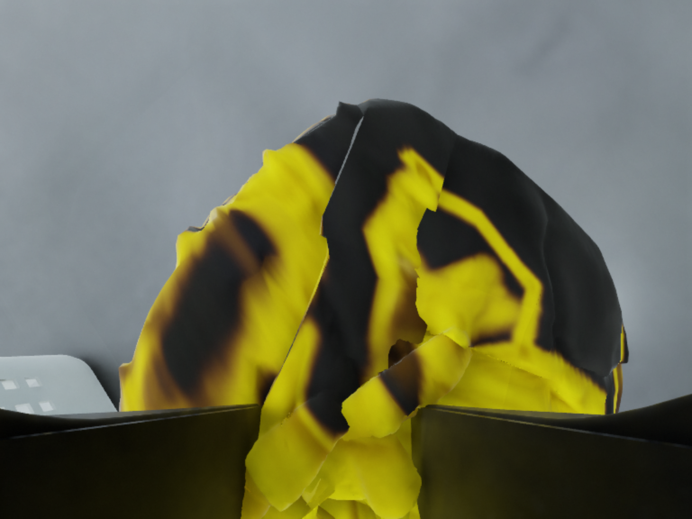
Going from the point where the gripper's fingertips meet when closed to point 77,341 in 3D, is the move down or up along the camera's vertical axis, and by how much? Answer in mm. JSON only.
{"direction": "down", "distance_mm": 31}

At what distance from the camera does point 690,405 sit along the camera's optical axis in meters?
0.022

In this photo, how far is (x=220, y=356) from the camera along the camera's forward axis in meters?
0.096

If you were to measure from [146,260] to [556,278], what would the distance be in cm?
32.4

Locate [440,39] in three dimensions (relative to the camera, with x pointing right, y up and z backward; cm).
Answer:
(6.9, 16.3, -33.6)

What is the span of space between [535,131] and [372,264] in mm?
266

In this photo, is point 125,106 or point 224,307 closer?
point 224,307

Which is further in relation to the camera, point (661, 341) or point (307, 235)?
point (661, 341)

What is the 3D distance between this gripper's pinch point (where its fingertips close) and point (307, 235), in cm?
4.2

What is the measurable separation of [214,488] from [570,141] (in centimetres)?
32.3

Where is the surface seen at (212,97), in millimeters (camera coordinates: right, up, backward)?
(-107, 130, -365)

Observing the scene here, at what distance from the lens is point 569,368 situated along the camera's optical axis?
0.104 meters

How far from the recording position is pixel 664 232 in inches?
11.57

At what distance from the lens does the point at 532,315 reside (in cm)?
10.2

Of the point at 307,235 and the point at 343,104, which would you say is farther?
the point at 343,104

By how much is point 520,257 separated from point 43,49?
46.4 centimetres

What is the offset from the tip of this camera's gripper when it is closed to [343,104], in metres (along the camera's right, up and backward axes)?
(0.002, 0.079, -0.038)

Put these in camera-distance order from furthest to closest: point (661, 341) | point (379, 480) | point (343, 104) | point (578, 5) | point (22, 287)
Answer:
point (22, 287)
point (578, 5)
point (661, 341)
point (343, 104)
point (379, 480)

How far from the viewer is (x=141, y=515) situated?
41 millimetres

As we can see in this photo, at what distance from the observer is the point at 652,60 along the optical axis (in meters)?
0.307

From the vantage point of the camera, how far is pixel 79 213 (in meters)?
0.375

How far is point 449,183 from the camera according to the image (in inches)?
4.50

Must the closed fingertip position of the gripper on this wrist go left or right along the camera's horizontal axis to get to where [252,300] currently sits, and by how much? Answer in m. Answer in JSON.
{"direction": "left", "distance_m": 0.018}

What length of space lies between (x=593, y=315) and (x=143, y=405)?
0.105 m

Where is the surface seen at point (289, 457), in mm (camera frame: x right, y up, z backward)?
(-9, -32, -73)

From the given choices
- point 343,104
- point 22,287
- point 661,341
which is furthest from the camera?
point 22,287

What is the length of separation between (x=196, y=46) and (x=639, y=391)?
410mm
